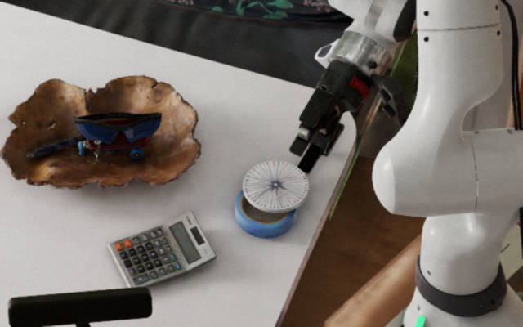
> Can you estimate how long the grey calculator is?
0.5 ft
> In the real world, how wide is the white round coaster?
0.3 ft
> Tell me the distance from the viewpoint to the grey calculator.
10.3 ft
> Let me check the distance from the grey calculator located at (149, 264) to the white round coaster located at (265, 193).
0.7 ft
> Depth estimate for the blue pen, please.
10.8 ft
